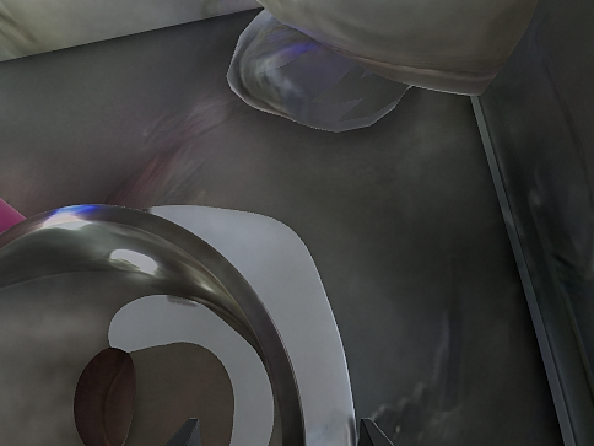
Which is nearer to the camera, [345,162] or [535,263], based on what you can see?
[535,263]

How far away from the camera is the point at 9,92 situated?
0.359 metres

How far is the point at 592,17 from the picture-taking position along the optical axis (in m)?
0.191

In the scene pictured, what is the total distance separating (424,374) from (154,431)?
141mm

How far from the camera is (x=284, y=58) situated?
9.46 inches

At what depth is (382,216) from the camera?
25.9 centimetres

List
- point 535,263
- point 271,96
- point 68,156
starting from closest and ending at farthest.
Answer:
point 535,263 < point 271,96 < point 68,156

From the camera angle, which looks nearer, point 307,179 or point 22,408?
point 22,408

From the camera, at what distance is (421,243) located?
0.248 metres

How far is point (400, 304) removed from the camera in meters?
0.236

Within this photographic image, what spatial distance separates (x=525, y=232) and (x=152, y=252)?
187 mm

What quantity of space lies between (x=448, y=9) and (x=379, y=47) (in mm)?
35

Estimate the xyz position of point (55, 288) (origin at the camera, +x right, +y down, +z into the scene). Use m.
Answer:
(-0.118, 0.032, 0.211)

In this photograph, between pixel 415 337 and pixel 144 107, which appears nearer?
pixel 415 337

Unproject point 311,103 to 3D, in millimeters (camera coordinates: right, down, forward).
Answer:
(8, -68, 252)

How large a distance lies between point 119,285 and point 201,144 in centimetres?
11.8

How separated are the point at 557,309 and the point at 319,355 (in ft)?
0.396

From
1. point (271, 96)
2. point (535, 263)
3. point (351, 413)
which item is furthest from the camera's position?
point (271, 96)

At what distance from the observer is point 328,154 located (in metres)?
0.282

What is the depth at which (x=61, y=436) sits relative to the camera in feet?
0.679

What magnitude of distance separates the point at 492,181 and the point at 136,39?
11.57 inches

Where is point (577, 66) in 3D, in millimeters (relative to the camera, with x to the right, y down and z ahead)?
(125, -70, 201)

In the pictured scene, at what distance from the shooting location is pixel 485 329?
0.224 meters
